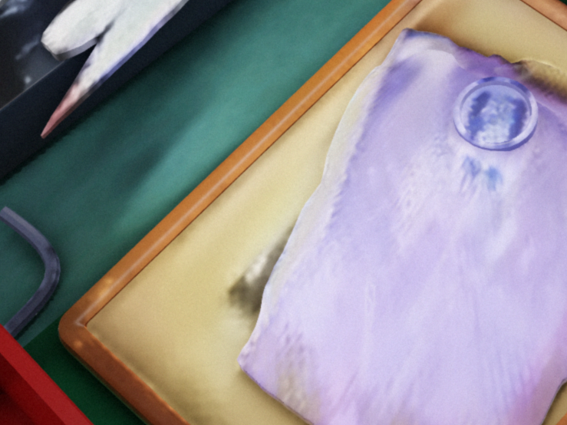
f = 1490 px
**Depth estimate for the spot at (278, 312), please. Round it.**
0.71 metres

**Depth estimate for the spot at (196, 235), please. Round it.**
0.75 metres

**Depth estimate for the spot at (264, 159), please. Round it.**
0.76 metres

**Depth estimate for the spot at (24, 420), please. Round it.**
0.73 metres

